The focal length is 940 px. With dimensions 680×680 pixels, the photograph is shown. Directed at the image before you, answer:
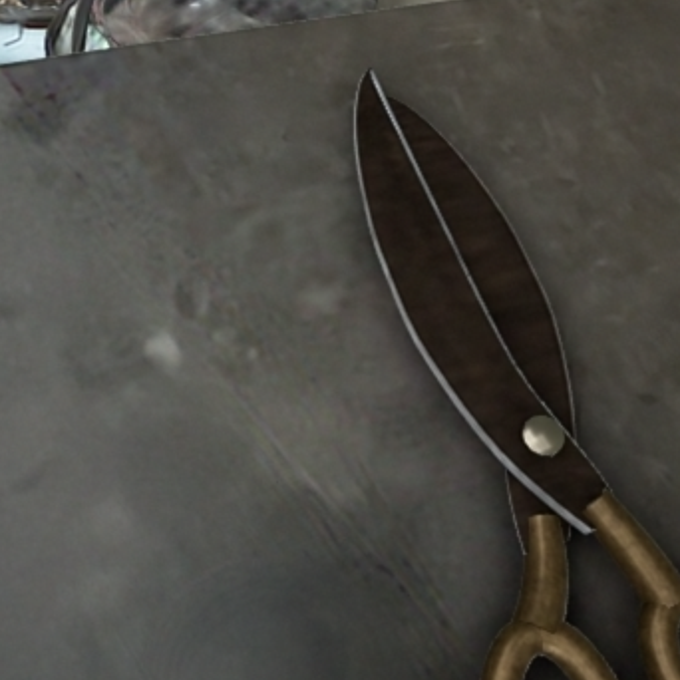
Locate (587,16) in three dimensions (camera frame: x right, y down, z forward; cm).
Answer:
(9.4, -12.4, 36.5)

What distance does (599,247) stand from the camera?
0.327m

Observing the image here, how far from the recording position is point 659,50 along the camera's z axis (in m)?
0.361

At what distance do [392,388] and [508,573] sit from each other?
0.218 ft

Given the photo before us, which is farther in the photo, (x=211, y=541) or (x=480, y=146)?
(x=480, y=146)

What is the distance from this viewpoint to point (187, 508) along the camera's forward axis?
0.932 feet

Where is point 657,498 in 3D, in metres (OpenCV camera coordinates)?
(0.097, 0.049, 0.295)

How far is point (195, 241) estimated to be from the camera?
1.046ft

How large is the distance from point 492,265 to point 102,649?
0.171 metres

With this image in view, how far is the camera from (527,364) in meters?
0.300

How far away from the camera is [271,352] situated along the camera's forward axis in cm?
30.5

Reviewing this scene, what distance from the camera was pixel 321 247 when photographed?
0.321 meters

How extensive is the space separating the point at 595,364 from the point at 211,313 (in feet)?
0.416

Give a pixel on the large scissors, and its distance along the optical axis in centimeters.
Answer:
(450, 319), 29.9 centimeters

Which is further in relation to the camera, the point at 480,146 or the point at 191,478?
the point at 480,146

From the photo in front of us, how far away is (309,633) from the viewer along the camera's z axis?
27.2 cm
